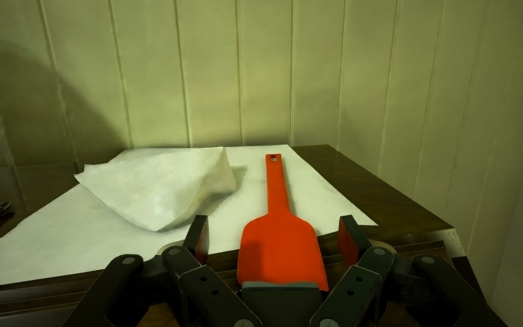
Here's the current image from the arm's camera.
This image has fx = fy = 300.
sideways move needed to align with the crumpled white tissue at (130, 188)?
5.5 in to the left

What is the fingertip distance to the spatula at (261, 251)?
1.1 in

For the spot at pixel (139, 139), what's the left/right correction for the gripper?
7.6 in to the left

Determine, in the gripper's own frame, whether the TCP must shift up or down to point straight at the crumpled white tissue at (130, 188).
down

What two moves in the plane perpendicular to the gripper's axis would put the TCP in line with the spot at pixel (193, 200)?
2.6 in to the left; 0.5 in down

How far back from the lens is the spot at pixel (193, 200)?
10.1 in

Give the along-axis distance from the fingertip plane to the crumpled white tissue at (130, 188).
4.3 in

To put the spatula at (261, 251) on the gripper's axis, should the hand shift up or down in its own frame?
down

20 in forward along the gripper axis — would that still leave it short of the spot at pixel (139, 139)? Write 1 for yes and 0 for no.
0

